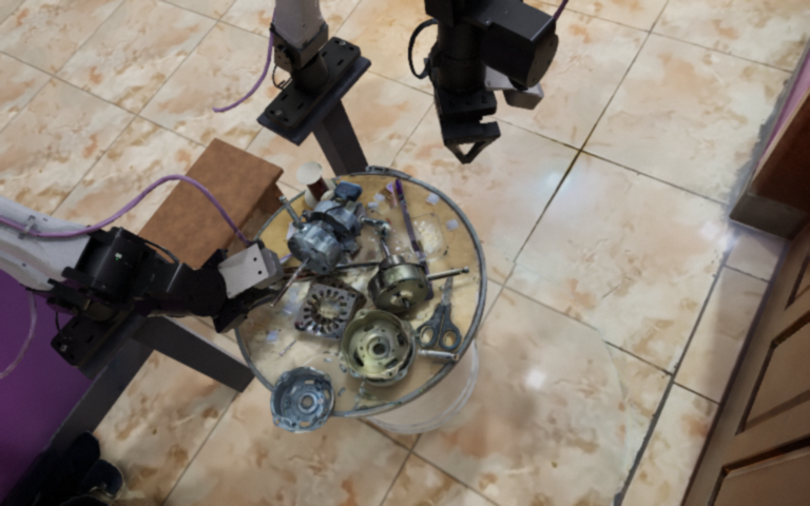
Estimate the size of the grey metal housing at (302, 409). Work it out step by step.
Physical span ≈ 8.8 cm
Edges: (302, 366), (302, 433)
Apparent span = 433 - 366 = 67 px
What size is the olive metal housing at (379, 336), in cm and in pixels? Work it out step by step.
Physical span ≈ 9.0 cm
Edges: (360, 375), (391, 314)
Apparent span = √((391 - 360)² + (375 - 314)²) = 68 px
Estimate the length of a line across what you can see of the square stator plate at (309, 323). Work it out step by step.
Physical span ≈ 7.6 cm
Edges: (317, 337), (335, 288)
Apparent span = √((335 - 317)² + (337 - 288)²) = 52 px
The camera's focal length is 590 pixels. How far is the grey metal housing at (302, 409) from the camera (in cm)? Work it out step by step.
Depth = focal length · physical span / apparent span = 590 · 8.8 / 67 = 77.5 cm
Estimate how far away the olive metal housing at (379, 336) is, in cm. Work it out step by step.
Depth = focal length · physical span / apparent span = 590 · 9.0 / 68 = 78.1 cm
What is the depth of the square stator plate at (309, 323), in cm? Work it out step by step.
Depth = focal length · physical span / apparent span = 590 · 7.6 / 52 = 86.2 cm
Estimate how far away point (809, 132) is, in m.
0.99
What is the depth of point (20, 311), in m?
1.08
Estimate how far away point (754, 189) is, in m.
1.18
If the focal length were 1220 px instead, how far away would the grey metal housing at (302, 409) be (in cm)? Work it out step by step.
Depth = focal length · physical span / apparent span = 1220 · 8.8 / 67 = 160.2 cm
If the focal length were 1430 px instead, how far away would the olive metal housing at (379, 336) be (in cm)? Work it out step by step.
Depth = focal length · physical span / apparent span = 1430 · 9.0 / 68 = 189.3 cm
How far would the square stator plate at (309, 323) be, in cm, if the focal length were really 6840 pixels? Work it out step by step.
Depth = focal length · physical span / apparent span = 6840 · 7.6 / 52 = 999.7 cm
